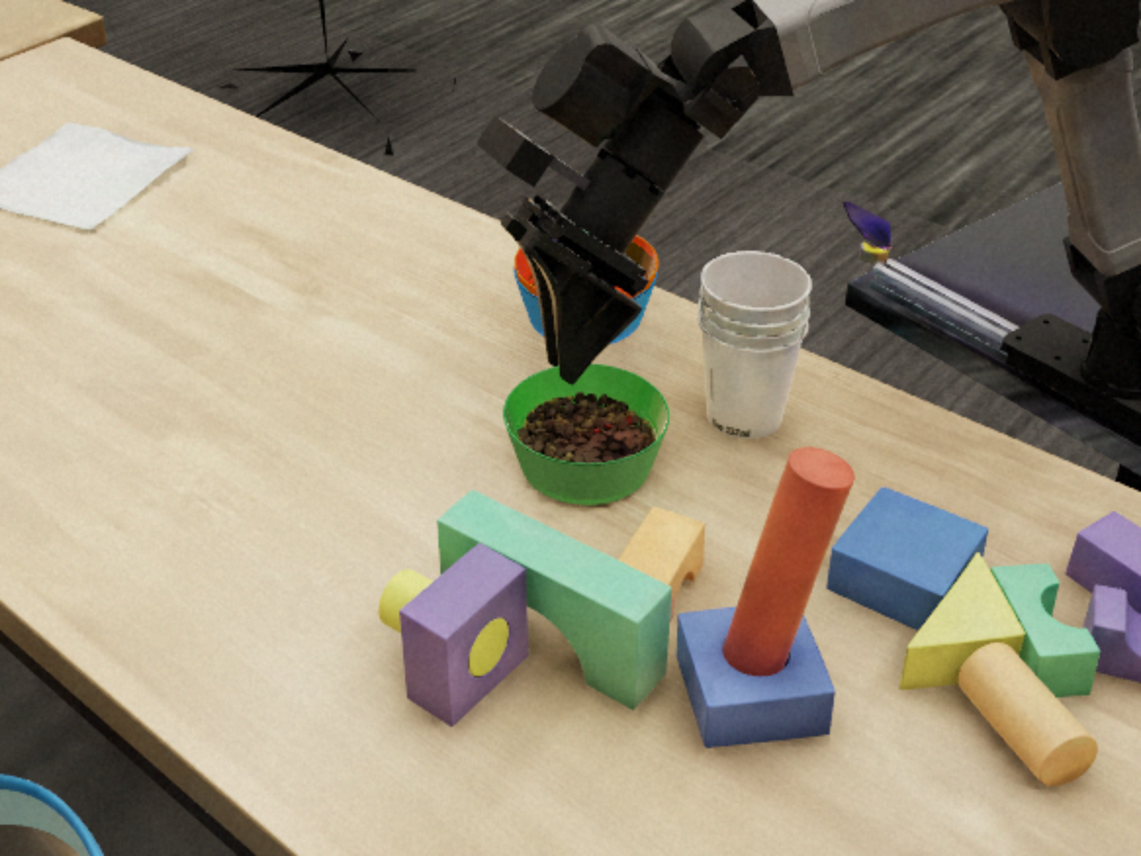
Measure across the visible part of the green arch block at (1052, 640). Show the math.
Real size ~ 8.6 cm
Edges: (1008, 566), (1084, 695)
Apparent size = sqrt((1084 - 1008)**2 + (695 - 566)**2) = 150 px
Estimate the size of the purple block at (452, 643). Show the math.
Real size ~ 10.2 cm
Edges: (405, 688), (526, 575)
Apparent size = sqrt((526 - 405)**2 + (688 - 575)**2) = 166 px
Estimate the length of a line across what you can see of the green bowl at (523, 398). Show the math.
Real size ~ 11.3 cm
Edges: (509, 434), (665, 434)
Apparent size = 665 - 509 = 156 px
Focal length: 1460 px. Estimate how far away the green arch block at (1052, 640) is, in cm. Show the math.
Distance = focal length * real size / apparent size = 1460 * 8.6 / 150 = 83.7 cm
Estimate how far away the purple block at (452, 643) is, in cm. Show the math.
Distance = focal length * real size / apparent size = 1460 * 10.2 / 166 = 89.7 cm
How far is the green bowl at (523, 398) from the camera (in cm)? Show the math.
Distance = focal length * real size / apparent size = 1460 * 11.3 / 156 = 105.8 cm
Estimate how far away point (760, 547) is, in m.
0.831
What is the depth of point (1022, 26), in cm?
106.2
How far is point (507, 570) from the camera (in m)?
0.882
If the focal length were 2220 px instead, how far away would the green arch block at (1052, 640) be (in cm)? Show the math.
Distance = focal length * real size / apparent size = 2220 * 8.6 / 150 = 127.3 cm
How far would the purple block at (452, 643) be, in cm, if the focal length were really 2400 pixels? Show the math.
Distance = focal length * real size / apparent size = 2400 * 10.2 / 166 = 147.5 cm
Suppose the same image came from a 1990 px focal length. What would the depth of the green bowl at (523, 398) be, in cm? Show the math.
Distance = focal length * real size / apparent size = 1990 * 11.3 / 156 = 144.1 cm
